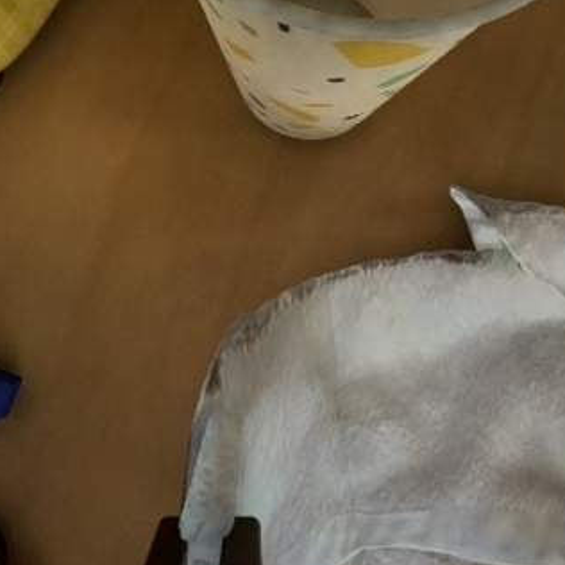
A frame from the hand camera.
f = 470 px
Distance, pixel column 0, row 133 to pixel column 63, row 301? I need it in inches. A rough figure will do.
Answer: Best guess: 3 inches.
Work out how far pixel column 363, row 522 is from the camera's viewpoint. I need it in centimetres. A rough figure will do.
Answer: 16 centimetres from the camera.
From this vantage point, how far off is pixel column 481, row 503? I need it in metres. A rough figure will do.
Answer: I'd estimate 0.17 metres.
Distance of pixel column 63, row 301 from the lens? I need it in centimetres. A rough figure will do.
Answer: Its depth is about 17 centimetres.
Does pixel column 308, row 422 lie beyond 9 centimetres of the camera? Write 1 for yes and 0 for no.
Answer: 1
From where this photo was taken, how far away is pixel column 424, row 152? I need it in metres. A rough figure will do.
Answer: About 0.18 metres from the camera.
